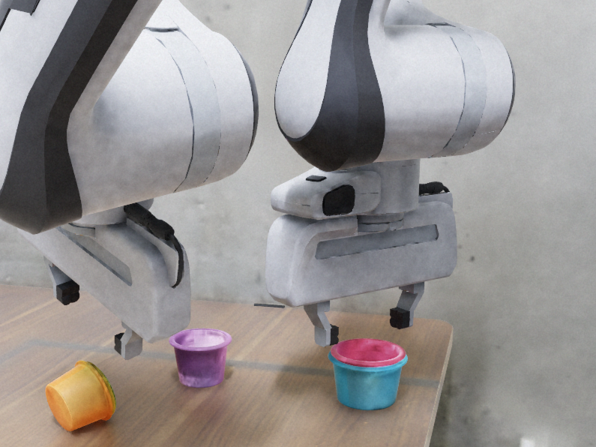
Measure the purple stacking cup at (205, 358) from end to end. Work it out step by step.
True span: about 5.2 cm
Endpoints: (175, 358), (226, 358)
Span in the image = 226 - 175 = 51 px
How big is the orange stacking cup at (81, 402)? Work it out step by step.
True span: about 5.0 cm
Endpoints: (65, 372), (91, 422)
Span in the image = sqrt((91 - 65)^2 + (422 - 372)^2) = 56 px
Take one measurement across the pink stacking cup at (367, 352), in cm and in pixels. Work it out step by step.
True span: about 7.0 cm
Endpoints: (330, 352), (405, 352)
Span in the image = 405 - 330 = 75 px
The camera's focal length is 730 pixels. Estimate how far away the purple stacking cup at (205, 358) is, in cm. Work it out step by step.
Depth = focal length * true span / span in the image = 730 * 5.2 / 51 = 74.4 cm
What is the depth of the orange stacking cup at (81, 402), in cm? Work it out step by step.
Depth = focal length * true span / span in the image = 730 * 5.0 / 56 = 65.2 cm
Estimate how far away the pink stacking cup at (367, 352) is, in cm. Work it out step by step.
Depth = focal length * true span / span in the image = 730 * 7.0 / 75 = 68.1 cm
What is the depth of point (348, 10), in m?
0.463
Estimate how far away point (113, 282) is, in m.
0.541
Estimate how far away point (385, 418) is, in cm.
67.4
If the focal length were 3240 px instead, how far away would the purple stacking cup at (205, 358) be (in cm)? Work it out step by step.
Depth = focal length * true span / span in the image = 3240 * 5.2 / 51 = 330.4 cm
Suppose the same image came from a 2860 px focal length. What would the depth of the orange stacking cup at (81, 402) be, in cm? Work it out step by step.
Depth = focal length * true span / span in the image = 2860 * 5.0 / 56 = 255.4 cm
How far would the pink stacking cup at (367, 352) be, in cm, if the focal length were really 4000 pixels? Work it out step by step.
Depth = focal length * true span / span in the image = 4000 * 7.0 / 75 = 373.3 cm
